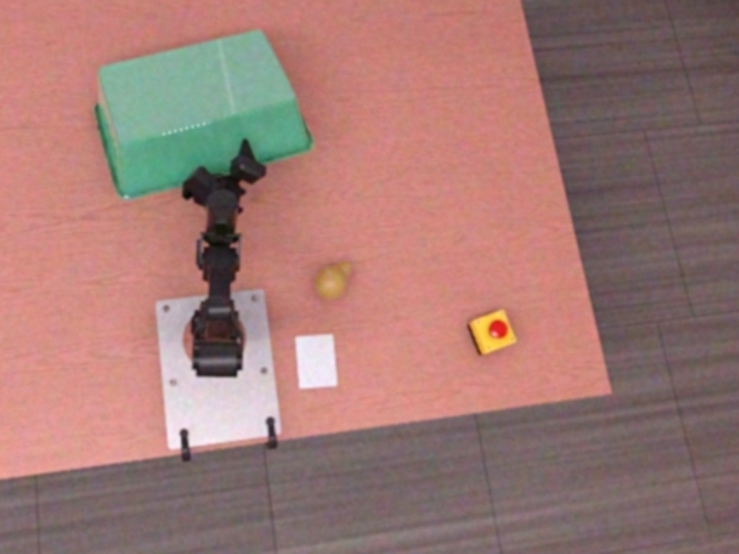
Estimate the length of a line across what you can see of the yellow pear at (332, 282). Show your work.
Actual size: about 7.7 cm
Opposite edges: (316, 289), (349, 275)
Size in the image = sqrt((349 - 316)^2 + (289 - 275)^2) = 36 px
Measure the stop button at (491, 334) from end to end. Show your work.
Actual size: about 6.9 cm
Opposite edges: (484, 316), (497, 349)
Size in the image = sqrt((497 - 484)^2 + (349 - 316)^2) = 35 px
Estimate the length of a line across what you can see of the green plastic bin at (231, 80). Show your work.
Actual size: about 41.2 cm
Opposite edges: (100, 137), (292, 89)
Size in the image = sqrt((292 - 100)^2 + (137 - 89)^2) = 198 px
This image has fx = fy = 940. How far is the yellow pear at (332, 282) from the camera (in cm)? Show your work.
Distance from the camera = focal length * actual size / size in the image = 940 * 7.7 / 36 = 201.1 cm
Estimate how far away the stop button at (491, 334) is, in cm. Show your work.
Distance from the camera = focal length * actual size / size in the image = 940 * 6.9 / 35 = 185.3 cm
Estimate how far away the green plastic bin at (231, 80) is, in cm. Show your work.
Distance from the camera = focal length * actual size / size in the image = 940 * 41.2 / 198 = 195.6 cm
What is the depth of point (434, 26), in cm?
216.6
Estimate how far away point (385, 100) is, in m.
2.091
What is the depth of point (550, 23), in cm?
306.4
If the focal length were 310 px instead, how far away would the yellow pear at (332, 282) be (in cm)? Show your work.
Distance from the camera = focal length * actual size / size in the image = 310 * 7.7 / 36 = 66.3 cm
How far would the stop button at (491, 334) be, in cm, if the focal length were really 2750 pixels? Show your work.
Distance from the camera = focal length * actual size / size in the image = 2750 * 6.9 / 35 = 542.1 cm
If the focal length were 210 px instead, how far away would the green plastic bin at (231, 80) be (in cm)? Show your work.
Distance from the camera = focal length * actual size / size in the image = 210 * 41.2 / 198 = 43.7 cm
